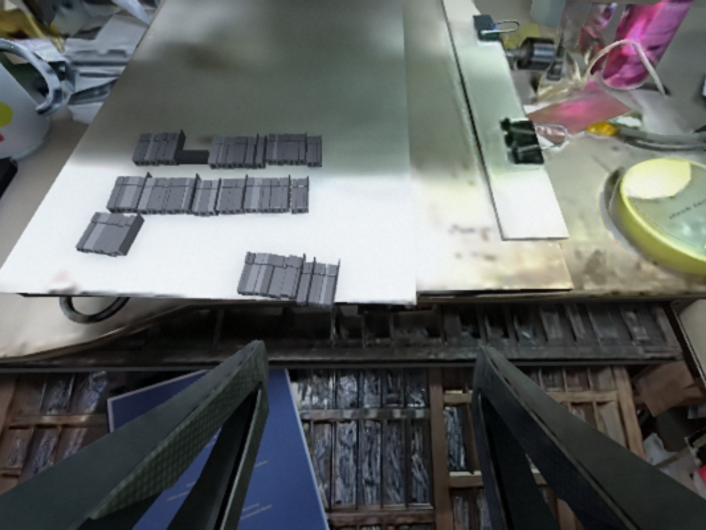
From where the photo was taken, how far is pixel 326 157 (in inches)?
8.66

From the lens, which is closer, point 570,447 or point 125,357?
point 570,447

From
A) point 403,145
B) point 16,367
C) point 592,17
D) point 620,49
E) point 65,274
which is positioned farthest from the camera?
point 592,17

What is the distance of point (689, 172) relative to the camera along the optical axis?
0.319 metres

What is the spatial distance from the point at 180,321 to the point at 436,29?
40.9 cm

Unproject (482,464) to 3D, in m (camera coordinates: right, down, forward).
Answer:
(0.036, 0.054, 0.087)

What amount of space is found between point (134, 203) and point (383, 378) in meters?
0.374

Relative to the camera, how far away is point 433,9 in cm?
32.1

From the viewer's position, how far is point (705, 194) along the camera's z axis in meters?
0.309

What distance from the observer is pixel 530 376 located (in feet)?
1.539

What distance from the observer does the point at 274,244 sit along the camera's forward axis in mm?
188

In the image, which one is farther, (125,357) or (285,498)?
(285,498)

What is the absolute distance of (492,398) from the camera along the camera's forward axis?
83 millimetres

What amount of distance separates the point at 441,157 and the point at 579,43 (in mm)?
388

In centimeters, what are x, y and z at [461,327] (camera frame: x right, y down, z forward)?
(13.5, 7.8, 39.7)

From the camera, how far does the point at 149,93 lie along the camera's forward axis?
0.802ft

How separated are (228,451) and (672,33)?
0.594 metres

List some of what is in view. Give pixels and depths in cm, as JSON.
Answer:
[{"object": "off-white plate", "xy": [439, 211], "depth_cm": 20.5}, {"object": "wooden type case drawer", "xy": [386, 514], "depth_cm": 39.7}, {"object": "yellow round shell", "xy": [682, 237], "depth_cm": 28.3}, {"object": "white mug", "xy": [7, 122], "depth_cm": 33.2}, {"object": "grey rectangular block", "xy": [123, 249], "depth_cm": 18.0}]
